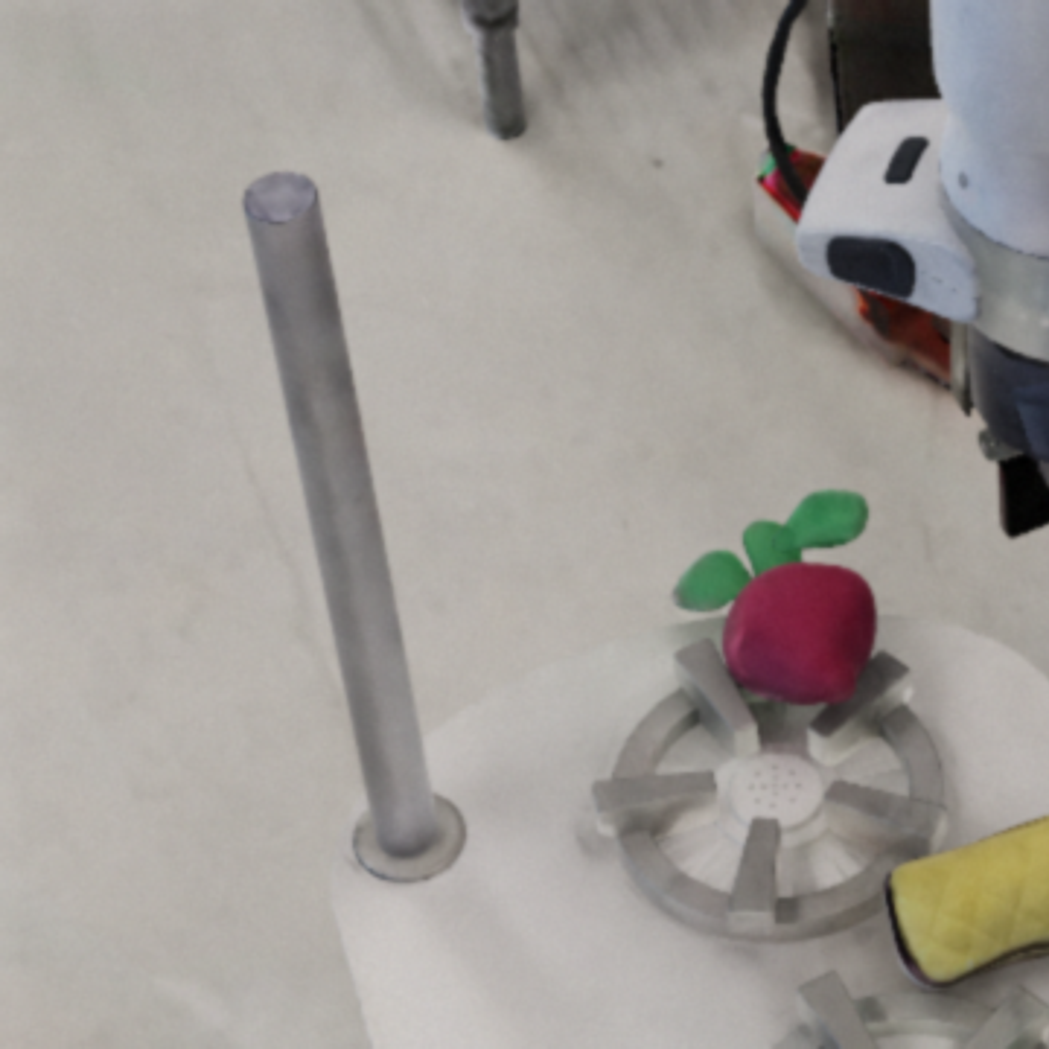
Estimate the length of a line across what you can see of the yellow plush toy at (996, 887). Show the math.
Real span ≈ 5.0 cm
Endpoints: (980, 839), (1021, 960)
Span in the image = √((1021 − 980)² + (960 − 839)²) = 128 px
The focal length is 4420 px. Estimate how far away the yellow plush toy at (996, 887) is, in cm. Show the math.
Depth = focal length × real span / span in the image = 4420 × 5.0 / 128 = 172.7 cm
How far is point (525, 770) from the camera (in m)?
1.751
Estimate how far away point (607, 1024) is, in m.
1.671
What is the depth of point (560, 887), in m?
1.713
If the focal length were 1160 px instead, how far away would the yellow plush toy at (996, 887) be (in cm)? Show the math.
Depth = focal length × real span / span in the image = 1160 × 5.0 / 128 = 45.3 cm
